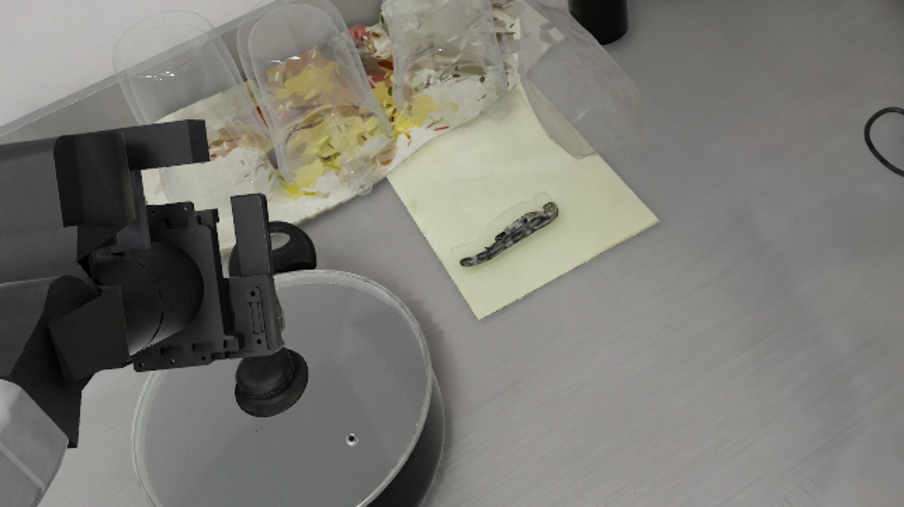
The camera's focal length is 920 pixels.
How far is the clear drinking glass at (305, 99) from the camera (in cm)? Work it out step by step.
True size ≈ 11.3 cm
Edges: (263, 114), (366, 78)
Size in the image = √((366 - 263)² + (114 - 78)²) = 109 px
Depth = focal length × true size / size in the image = 920 × 11.3 / 109 = 95.4 cm
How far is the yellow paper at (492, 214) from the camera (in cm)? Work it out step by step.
True size ≈ 19.1 cm
Edges: (434, 252), (578, 159)
Size in the image = √((578 - 434)² + (252 - 159)²) = 171 px
Depth = focal length × true size / size in the image = 920 × 19.1 / 171 = 102.8 cm
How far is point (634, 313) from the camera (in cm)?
87.1
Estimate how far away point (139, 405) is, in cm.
75.4
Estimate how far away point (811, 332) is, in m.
0.83
